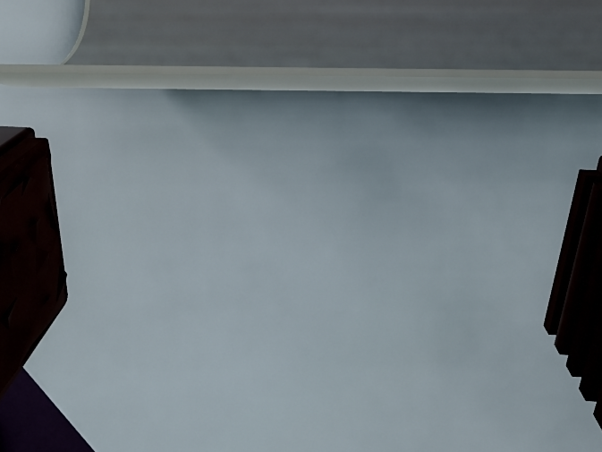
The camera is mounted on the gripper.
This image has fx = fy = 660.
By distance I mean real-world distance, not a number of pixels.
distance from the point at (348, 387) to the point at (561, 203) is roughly 67 millimeters
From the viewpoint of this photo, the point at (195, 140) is 155 millimeters away.
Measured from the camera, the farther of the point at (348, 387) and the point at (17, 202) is the point at (348, 387).
